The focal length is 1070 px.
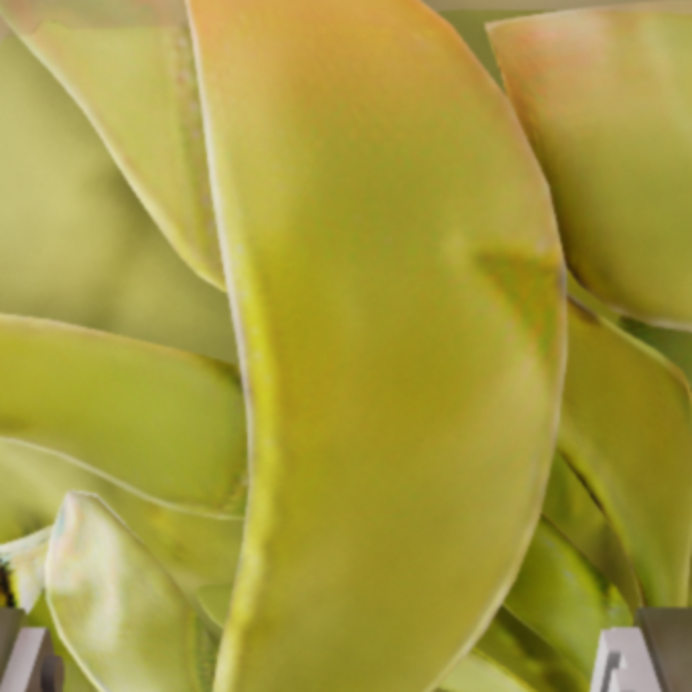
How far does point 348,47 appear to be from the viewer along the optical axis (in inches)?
3.36

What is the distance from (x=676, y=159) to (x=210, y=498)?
0.172 feet

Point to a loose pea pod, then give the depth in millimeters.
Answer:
(388, 268), 88 millimeters

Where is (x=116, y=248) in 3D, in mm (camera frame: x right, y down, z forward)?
(-23, -9, 107)

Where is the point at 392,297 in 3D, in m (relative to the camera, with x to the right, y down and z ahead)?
(0.004, -0.004, 0.089)

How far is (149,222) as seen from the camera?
10.9 cm

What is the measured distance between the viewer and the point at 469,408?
0.299 ft

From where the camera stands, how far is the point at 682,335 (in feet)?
0.357

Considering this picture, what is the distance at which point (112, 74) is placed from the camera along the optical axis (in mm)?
93

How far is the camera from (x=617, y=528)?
0.324 ft

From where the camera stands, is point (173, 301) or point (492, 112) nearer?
point (492, 112)

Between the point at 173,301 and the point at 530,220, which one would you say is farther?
the point at 173,301

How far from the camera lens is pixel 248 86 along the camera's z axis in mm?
88

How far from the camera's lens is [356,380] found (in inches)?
3.59

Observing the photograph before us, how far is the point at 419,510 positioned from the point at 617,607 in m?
0.034

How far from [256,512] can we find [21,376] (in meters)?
0.024
